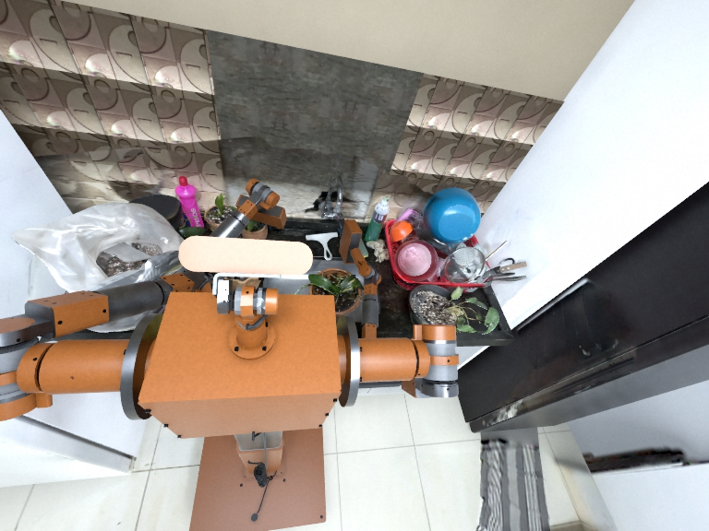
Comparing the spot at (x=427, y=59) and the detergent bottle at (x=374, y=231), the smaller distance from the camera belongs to the spot at (x=427, y=59).
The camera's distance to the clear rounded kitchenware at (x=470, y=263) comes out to 128.3 centimetres.
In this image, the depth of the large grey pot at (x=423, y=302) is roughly 121.9 centimetres.
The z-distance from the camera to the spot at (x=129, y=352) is 44.3 centimetres.
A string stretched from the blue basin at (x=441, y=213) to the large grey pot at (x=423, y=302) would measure 35.5 centimetres.
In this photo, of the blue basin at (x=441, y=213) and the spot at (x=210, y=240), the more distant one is the blue basin at (x=441, y=213).
